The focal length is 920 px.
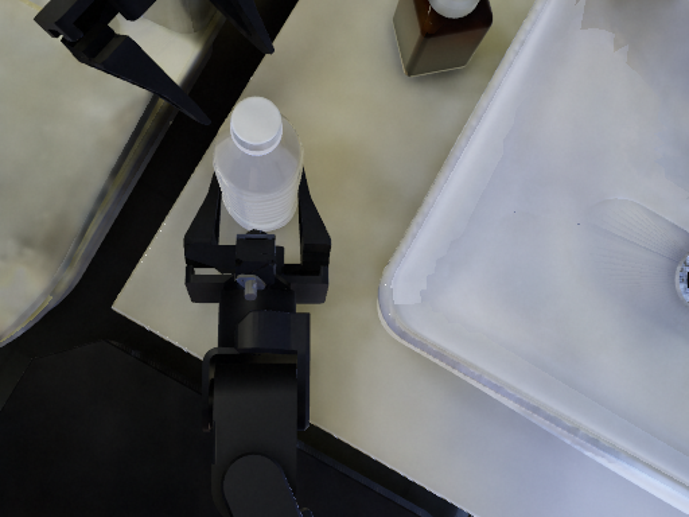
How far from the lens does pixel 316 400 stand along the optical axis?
0.75 meters

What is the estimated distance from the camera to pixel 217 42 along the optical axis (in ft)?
4.64

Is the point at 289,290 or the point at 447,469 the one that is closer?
the point at 289,290

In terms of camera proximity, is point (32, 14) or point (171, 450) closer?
point (32, 14)

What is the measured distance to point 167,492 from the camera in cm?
108.0

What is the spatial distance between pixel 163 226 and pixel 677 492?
1.448 feet

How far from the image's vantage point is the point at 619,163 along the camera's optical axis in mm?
764

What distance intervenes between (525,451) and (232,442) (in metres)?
0.27

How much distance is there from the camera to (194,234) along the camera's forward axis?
652 mm

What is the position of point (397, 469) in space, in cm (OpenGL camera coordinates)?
(4.3, -17.2, -74.8)

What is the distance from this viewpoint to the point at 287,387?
634 mm

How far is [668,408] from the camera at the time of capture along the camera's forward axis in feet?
2.43

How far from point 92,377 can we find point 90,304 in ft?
0.91

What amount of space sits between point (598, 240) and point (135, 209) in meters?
0.80

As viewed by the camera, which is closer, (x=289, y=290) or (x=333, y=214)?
(x=289, y=290)

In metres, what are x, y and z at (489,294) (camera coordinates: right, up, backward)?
(0.117, -0.029, -0.744)

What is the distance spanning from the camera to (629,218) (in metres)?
0.77

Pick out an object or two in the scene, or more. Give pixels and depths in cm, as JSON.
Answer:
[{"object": "brown dispenser bottle", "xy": [427, 46], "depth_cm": 71.7}, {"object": "white capped bottle", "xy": [261, 132], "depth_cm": 54.5}]
